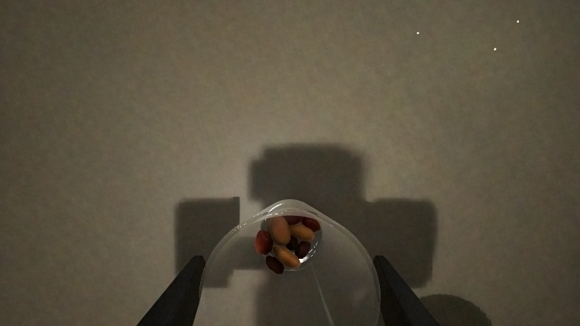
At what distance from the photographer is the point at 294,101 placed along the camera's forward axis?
172 millimetres

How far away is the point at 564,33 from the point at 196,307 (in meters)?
0.308

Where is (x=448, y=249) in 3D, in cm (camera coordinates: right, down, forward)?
(12.5, 6.9, 17.7)

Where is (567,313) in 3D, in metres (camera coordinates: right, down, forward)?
(0.223, 0.121, 0.179)

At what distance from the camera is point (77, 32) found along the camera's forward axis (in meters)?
0.170

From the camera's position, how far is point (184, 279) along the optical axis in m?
0.098

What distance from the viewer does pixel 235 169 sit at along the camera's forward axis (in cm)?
17.5

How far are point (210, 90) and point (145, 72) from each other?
51mm

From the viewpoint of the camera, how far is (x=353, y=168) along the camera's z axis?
0.174m

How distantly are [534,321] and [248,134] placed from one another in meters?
0.273

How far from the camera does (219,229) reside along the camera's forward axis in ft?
0.580

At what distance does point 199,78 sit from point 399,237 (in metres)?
0.199

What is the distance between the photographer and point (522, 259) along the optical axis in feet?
0.582

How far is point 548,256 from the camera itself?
6.98 inches
